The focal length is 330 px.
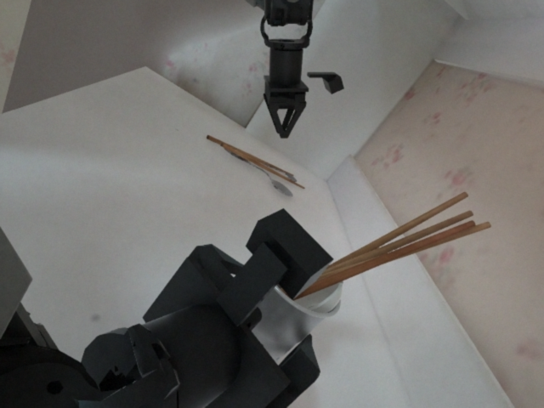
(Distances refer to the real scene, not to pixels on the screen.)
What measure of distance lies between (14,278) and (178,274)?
0.12 metres

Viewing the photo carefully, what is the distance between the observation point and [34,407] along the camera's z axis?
10.4cm

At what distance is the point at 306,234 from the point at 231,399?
115 mm

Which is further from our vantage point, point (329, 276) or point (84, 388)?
point (329, 276)

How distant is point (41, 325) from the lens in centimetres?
13.8

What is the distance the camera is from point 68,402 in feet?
0.36

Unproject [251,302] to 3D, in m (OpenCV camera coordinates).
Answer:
(-0.012, 0.054, 0.182)

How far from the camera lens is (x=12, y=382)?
108 millimetres

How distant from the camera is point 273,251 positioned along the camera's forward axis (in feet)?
0.58

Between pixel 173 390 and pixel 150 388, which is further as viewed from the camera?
pixel 173 390

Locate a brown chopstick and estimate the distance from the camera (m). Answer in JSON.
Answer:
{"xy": [436, 209], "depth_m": 0.254}

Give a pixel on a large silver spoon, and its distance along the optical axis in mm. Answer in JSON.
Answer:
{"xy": [279, 186], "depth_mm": 698}

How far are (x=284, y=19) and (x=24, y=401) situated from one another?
54.5 centimetres

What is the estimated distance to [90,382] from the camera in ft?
0.42

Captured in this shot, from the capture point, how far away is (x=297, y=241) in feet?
0.60

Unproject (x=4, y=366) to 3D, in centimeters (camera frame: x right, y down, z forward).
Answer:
(-9.3, 5.7, 11.5)

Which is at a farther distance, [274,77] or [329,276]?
[274,77]

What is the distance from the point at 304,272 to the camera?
17.0 centimetres

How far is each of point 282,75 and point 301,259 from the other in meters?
0.46
